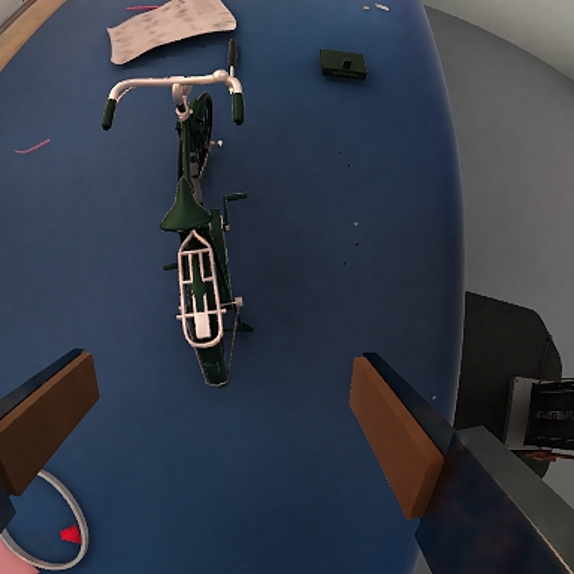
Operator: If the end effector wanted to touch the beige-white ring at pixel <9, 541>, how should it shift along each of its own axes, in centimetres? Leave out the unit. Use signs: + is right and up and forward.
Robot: -17, -17, 3
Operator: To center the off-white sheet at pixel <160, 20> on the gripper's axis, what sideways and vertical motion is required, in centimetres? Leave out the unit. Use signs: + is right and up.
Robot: -10, 29
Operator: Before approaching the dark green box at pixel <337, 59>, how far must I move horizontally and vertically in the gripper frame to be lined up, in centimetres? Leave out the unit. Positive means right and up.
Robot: 9, 20
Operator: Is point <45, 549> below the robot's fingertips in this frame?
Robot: yes
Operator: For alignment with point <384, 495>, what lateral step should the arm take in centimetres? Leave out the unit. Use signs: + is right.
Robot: 9
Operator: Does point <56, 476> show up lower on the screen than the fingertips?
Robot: yes
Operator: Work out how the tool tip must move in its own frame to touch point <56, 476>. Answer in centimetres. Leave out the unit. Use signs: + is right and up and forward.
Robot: -12, -11, 6
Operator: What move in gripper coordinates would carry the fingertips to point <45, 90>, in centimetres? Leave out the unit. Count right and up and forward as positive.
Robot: -22, 20, 22
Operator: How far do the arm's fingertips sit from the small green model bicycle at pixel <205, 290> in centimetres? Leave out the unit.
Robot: 4
